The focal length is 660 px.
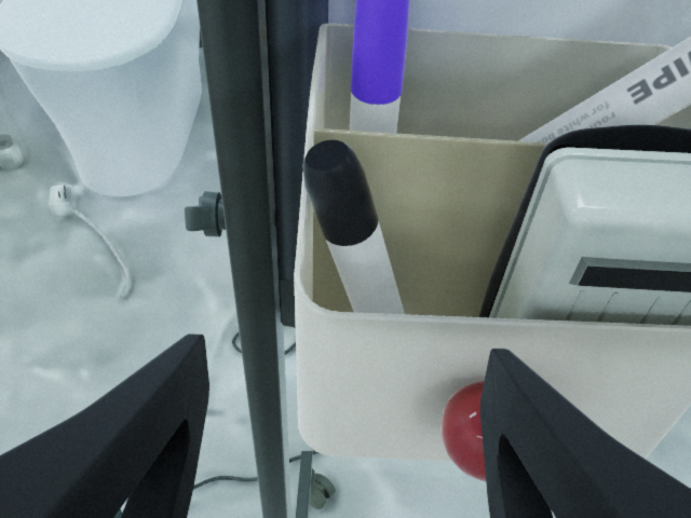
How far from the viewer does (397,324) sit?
0.559 feet

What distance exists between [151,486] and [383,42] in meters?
0.14

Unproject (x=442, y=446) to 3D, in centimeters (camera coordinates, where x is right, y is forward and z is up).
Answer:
(3.2, 21.7, -6.2)

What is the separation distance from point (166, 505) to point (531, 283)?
0.370 ft

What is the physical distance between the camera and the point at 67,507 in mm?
63

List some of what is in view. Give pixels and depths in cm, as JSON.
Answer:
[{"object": "marker", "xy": [362, 274], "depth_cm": 19.9}, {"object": "white plug", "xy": [57, 199], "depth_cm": 153.7}]

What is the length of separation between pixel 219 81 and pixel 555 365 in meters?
0.14

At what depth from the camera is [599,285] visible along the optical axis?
0.16m

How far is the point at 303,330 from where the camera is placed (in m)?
0.18

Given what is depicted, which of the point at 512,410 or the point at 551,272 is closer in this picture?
the point at 512,410

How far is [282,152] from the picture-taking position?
0.26 meters

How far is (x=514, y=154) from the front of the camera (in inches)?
7.48

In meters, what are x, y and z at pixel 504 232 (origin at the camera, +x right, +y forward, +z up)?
(0.051, 0.213, 0.009)

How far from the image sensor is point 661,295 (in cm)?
16.7

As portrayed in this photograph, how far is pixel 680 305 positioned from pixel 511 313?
4.5 cm

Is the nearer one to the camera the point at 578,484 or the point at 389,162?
the point at 578,484

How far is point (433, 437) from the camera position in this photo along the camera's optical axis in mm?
213

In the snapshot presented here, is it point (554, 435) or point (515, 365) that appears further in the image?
point (515, 365)
